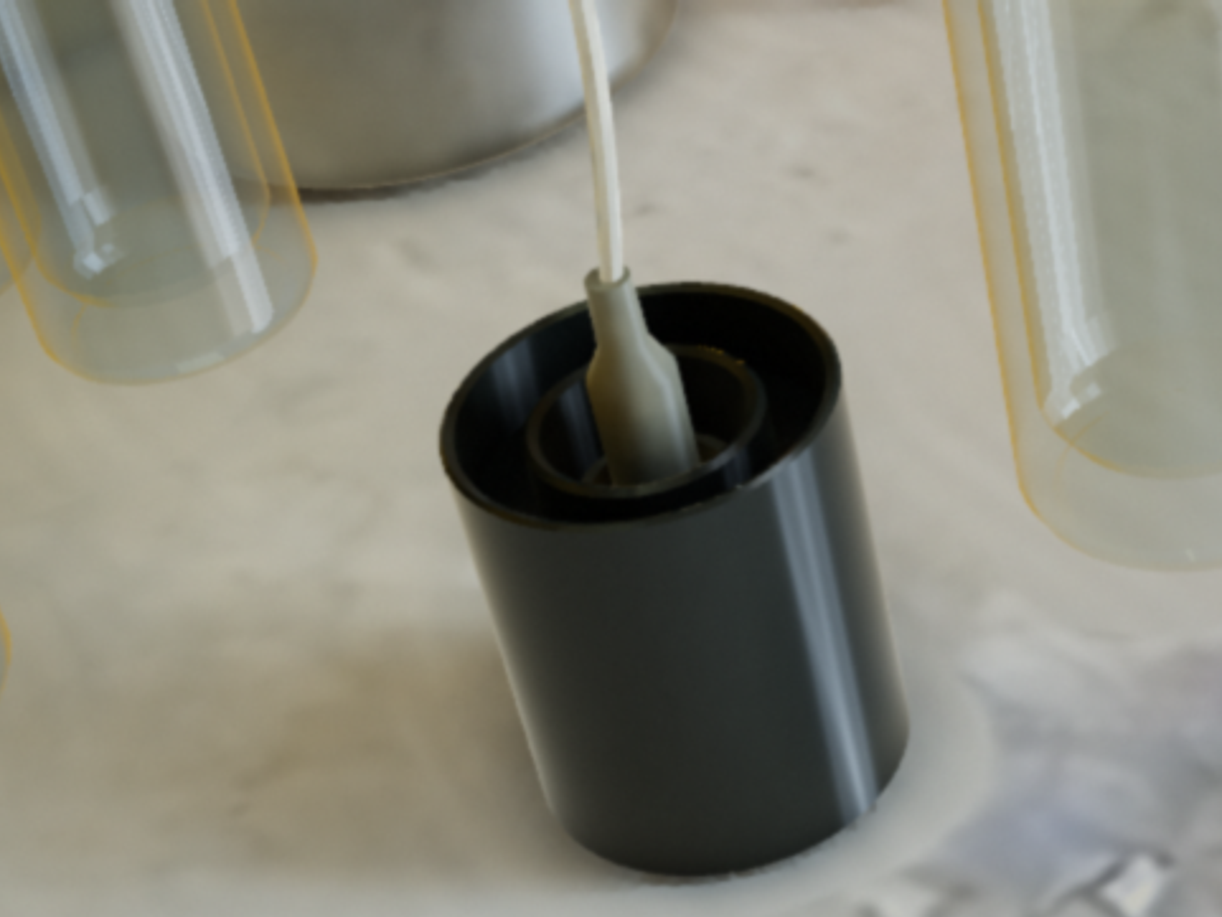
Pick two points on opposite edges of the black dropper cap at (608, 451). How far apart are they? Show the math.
Real size ≈ 3.1 cm
Opposite edges: (452, 499), (843, 379)
Apparent size = √((843 − 452)² + (499 − 379)²) = 409 px
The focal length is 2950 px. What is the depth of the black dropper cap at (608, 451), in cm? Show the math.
Distance from the camera = focal length × real size / apparent size = 2950 × 3.1 / 409 = 22.4 cm
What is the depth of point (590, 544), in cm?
21.9
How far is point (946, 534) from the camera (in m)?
0.27
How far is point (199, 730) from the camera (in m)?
0.27
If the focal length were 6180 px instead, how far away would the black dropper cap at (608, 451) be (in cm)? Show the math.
Distance from the camera = focal length × real size / apparent size = 6180 × 3.1 / 409 = 46.8 cm
